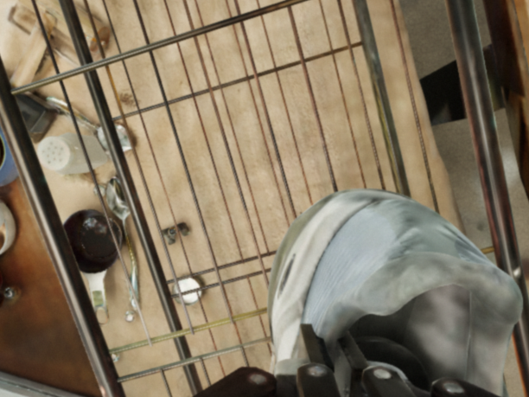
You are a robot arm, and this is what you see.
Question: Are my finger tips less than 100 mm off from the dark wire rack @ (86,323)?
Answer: no

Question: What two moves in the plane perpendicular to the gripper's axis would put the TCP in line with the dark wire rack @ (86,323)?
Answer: 141 mm to the left, then 30 mm down

